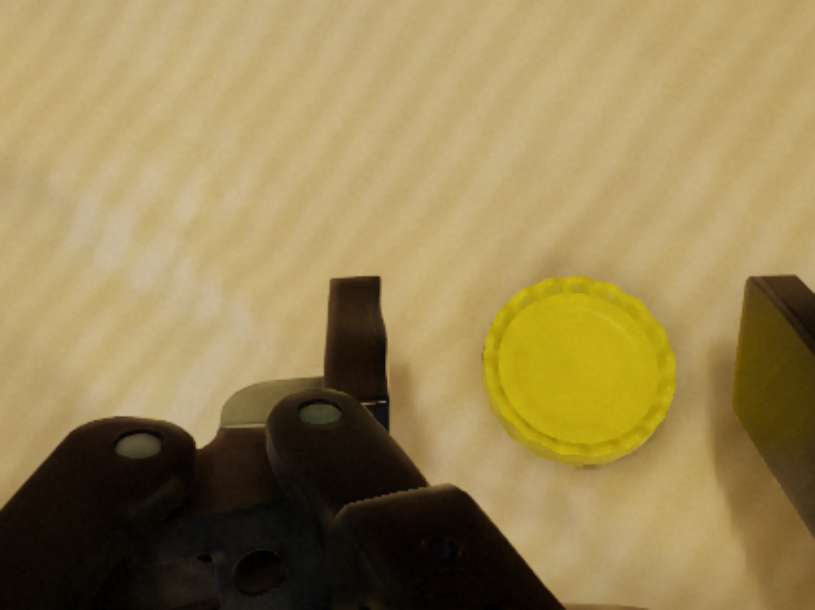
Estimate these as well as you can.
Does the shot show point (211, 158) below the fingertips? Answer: nope
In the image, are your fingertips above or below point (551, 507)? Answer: above
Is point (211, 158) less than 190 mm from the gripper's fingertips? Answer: yep
